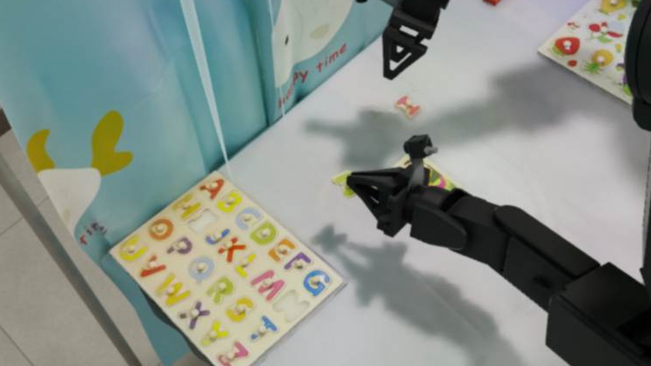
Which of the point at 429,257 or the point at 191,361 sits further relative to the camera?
the point at 191,361

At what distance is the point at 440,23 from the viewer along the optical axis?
4.706 ft

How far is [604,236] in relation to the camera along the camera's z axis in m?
1.188

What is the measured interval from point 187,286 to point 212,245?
0.075 metres

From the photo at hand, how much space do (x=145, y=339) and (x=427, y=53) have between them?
1.015 meters

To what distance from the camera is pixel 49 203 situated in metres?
2.130

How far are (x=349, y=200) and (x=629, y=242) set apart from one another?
42.0 centimetres

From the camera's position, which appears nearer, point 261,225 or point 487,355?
point 487,355

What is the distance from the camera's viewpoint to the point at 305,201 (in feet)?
4.068

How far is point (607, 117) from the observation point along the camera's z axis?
1.306 metres

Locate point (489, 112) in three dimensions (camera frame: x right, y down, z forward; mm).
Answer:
(275, -119, 1321)

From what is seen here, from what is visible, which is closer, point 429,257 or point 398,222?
point 398,222

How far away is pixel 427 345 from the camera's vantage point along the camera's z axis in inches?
43.56

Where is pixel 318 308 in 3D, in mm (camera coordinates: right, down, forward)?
(-11, 182, 1142)

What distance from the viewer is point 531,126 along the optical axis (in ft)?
4.273

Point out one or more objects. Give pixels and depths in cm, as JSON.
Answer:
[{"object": "wooden fruit peg board", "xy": [604, 81], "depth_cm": 133.9}, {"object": "wooden alphabet peg board", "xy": [296, 306], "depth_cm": 114.0}]

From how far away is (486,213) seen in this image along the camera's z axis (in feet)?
3.371

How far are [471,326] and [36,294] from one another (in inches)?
50.60
